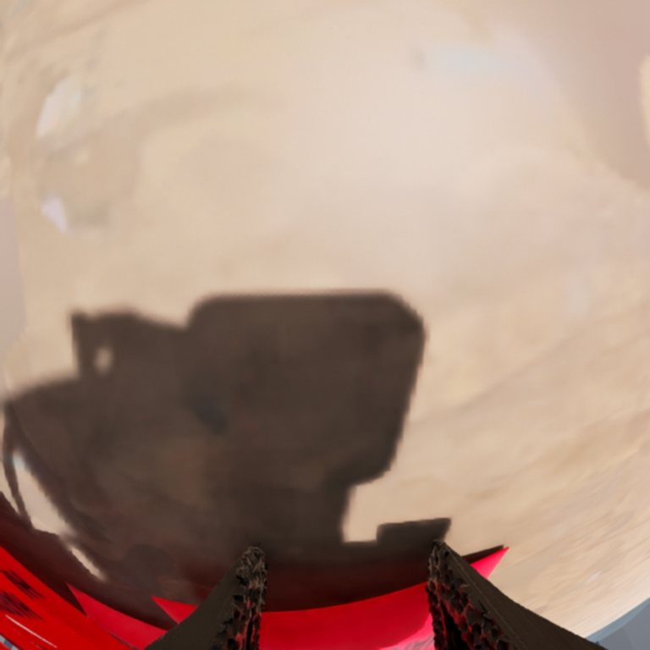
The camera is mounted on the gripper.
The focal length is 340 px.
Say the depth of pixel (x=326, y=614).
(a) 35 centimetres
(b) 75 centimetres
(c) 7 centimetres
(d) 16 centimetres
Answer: (c) 7 centimetres
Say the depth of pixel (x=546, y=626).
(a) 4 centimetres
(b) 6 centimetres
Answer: (a) 4 centimetres
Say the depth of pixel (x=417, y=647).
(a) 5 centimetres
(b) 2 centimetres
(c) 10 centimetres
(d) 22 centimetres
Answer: (c) 10 centimetres
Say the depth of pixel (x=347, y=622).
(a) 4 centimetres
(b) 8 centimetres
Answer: (b) 8 centimetres
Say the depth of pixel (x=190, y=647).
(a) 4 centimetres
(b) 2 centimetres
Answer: (a) 4 centimetres
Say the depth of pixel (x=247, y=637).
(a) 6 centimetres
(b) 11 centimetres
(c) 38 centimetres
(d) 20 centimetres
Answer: (a) 6 centimetres
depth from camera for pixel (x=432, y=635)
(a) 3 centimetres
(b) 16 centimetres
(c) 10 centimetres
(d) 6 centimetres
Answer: (c) 10 centimetres
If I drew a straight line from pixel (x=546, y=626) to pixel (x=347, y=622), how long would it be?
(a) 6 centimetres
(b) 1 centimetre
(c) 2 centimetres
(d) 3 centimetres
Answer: (a) 6 centimetres
